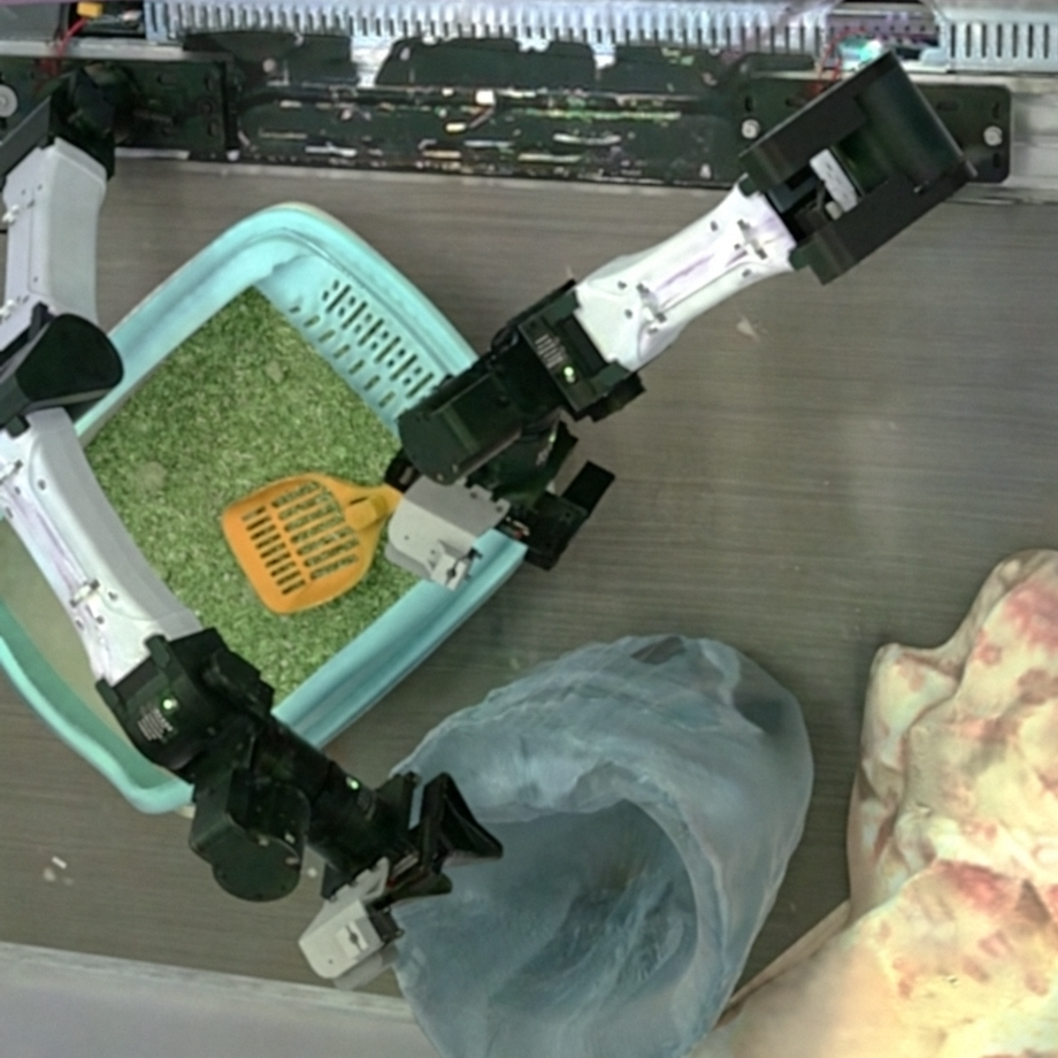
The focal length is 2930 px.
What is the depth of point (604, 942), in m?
2.216
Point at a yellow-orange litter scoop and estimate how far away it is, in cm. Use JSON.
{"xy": [269, 591], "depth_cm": 233.9}
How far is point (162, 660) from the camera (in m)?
1.868
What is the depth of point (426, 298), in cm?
226.8
